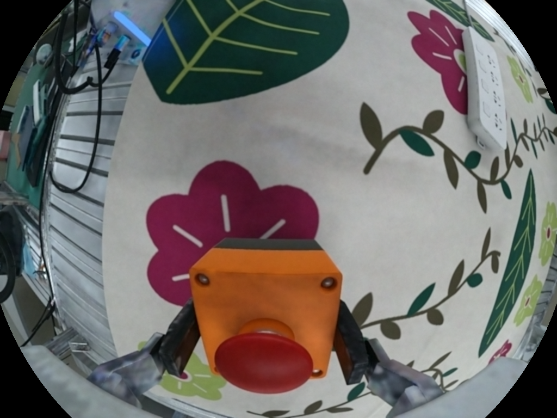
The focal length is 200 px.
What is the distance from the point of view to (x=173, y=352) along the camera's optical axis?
2.41 inches

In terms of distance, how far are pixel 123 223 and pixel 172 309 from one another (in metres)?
0.109

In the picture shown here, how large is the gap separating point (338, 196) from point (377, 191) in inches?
1.53

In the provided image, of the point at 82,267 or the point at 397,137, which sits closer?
the point at 397,137

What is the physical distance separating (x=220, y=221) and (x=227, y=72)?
0.480 ft

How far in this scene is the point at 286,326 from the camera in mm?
86

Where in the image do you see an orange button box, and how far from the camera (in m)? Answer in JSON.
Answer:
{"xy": [286, 305], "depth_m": 0.087}

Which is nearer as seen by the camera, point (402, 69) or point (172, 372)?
point (172, 372)

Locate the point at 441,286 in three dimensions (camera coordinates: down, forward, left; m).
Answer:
(0.093, 0.178, -0.198)

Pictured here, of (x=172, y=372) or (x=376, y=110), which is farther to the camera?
(x=376, y=110)

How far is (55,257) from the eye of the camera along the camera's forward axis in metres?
0.199

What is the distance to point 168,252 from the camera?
0.181 meters

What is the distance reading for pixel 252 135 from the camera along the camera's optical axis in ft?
0.570

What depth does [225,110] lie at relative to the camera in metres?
0.171

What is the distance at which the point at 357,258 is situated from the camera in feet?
0.583

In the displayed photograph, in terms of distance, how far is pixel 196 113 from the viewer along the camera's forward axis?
0.550ft

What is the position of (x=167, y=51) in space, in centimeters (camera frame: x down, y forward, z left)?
(-15.4, 13.6, 10.9)

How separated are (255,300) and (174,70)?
210 mm

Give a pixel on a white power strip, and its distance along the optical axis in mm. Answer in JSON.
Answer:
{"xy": [489, 134], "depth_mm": 138}
